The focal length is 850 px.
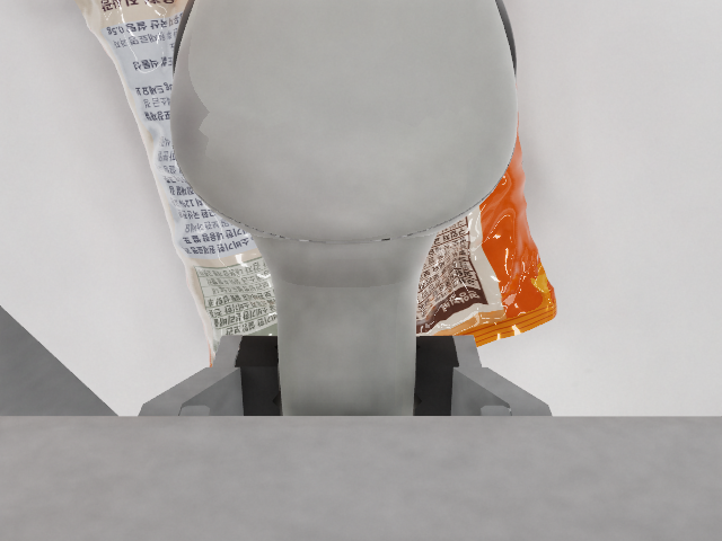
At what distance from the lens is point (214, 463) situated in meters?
0.139

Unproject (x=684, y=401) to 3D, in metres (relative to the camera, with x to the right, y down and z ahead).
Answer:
(0.160, 0.065, 0.420)

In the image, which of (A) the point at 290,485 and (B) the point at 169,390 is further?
(B) the point at 169,390

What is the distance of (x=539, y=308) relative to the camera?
34.4cm

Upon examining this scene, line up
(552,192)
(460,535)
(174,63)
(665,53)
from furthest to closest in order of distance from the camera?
(552,192) > (665,53) > (174,63) > (460,535)

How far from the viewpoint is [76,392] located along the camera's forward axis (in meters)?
1.312

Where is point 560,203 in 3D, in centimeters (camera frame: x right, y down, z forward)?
(8.8, -3.0, 37.7)

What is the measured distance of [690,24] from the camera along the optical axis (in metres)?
0.345

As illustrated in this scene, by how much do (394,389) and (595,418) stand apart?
0.136 feet

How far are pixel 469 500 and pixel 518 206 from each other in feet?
0.696

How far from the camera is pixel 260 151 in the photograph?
5.37 inches

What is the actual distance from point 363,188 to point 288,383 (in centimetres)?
5.9

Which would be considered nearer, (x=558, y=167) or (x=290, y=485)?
(x=290, y=485)

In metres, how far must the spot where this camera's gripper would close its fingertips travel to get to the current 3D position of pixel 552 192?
0.198

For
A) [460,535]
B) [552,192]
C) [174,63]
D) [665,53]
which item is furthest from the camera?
[552,192]

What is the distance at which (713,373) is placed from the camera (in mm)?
413

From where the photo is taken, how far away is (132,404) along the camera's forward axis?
42.3 cm

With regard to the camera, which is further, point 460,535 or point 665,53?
point 665,53

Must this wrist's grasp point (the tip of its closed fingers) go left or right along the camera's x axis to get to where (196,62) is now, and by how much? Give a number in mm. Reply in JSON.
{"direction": "left", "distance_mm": 27}

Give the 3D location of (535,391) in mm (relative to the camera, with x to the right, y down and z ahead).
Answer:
(86, 60, 418)

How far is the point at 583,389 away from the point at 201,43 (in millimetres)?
311

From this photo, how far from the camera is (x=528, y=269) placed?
0.338 m

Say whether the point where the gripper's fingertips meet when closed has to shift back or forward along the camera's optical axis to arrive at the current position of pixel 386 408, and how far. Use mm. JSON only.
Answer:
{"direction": "back", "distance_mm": 31}

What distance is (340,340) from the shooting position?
6.58 inches

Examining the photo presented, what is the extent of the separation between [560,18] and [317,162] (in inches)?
9.57

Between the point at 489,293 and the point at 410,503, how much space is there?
0.210 metres

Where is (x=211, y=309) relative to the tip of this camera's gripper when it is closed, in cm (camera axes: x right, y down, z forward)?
(-5.7, -0.6, 13.8)
